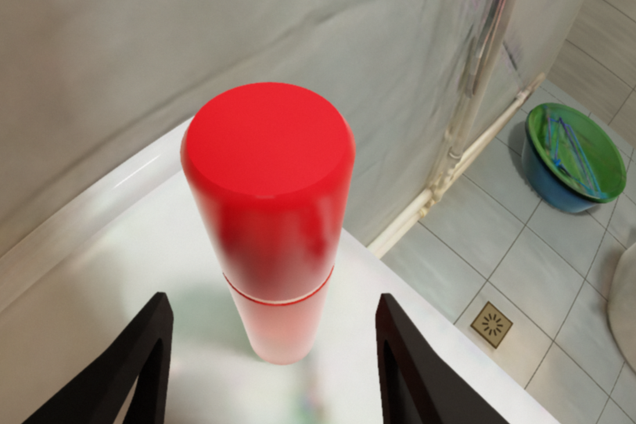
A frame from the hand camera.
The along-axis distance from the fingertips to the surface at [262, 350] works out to 1.0 centimeters.
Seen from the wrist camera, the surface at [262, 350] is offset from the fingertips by 0.6 centimeters to the left.
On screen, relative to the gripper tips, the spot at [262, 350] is lower.
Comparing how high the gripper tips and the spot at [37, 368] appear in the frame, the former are higher.
